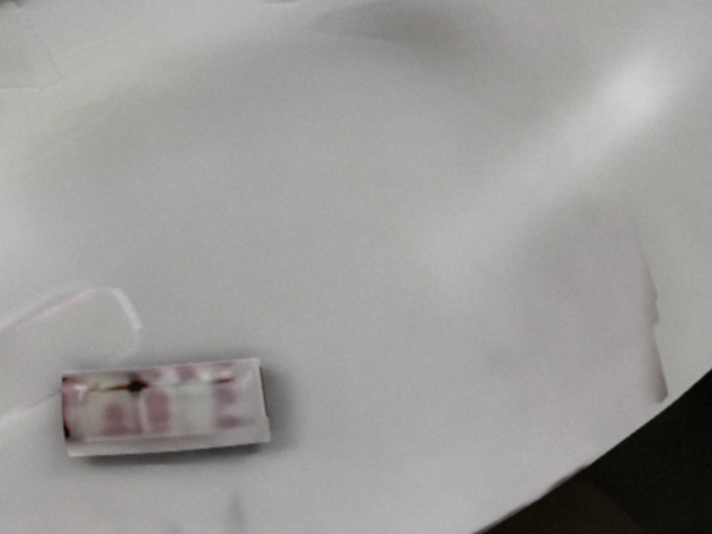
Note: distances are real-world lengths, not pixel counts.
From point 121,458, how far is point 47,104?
0.549 ft

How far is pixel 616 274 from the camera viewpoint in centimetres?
25.2

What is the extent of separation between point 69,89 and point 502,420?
0.254m

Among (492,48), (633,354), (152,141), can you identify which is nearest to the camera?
(152,141)

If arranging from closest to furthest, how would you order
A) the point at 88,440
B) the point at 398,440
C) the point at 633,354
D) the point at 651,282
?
1. the point at 88,440
2. the point at 398,440
3. the point at 633,354
4. the point at 651,282

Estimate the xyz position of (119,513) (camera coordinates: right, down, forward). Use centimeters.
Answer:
(-8.5, 9.1, 15.8)

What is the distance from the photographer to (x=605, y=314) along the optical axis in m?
0.240

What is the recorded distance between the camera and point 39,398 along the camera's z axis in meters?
0.164

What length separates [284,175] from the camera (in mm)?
225

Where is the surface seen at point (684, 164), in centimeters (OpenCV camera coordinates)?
(23.2, -6.9, 30.6)

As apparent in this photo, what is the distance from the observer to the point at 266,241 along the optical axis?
211 mm

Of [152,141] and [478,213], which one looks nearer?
[152,141]

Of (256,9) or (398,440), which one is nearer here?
(398,440)

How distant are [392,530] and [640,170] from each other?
0.844 ft

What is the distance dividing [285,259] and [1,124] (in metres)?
0.155

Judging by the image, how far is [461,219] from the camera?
23.9 centimetres

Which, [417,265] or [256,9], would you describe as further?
[256,9]

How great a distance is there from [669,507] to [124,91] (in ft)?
4.542

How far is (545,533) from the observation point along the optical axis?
0.602 meters

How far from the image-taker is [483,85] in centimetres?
27.9

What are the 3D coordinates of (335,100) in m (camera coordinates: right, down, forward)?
(-0.010, -0.084, 0.248)

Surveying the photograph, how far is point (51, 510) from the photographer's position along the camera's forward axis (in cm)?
15.1

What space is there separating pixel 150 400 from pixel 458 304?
0.436 ft
